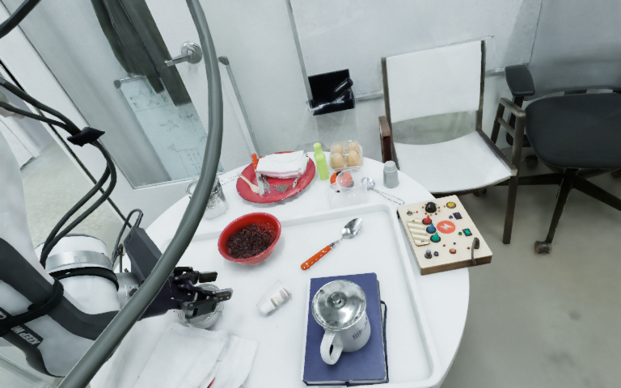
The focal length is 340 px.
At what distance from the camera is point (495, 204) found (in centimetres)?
179.4

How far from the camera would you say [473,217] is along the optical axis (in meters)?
1.760

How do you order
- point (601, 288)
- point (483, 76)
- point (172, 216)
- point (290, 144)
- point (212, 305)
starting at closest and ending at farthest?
1. point (212, 305)
2. point (172, 216)
3. point (601, 288)
4. point (483, 76)
5. point (290, 144)

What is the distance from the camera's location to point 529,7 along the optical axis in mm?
1471

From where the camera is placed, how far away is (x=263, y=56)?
1.640 metres

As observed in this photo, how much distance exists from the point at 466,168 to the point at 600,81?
0.678 m

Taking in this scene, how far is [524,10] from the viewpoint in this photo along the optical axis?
147.7 centimetres

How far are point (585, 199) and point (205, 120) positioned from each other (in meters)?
1.920

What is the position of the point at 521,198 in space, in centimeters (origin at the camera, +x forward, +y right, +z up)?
(179.1, 109.7, -2.3)

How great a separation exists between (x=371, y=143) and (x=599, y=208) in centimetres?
113.7

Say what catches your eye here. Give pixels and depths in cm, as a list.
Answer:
- red plate (251,196): 104.3 cm
- wooden button board (448,237): 76.4 cm
- chair (404,85): 162.1 cm
- white shaker (281,294): 73.0 cm

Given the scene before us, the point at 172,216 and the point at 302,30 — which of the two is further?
the point at 302,30

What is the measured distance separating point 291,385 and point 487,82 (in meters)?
1.676

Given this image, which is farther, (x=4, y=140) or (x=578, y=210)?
(x=578, y=210)

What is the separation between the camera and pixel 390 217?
86.1 cm

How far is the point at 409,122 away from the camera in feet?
6.081

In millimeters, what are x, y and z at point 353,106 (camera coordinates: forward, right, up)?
(1673, 211, 427)

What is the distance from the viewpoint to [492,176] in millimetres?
1376
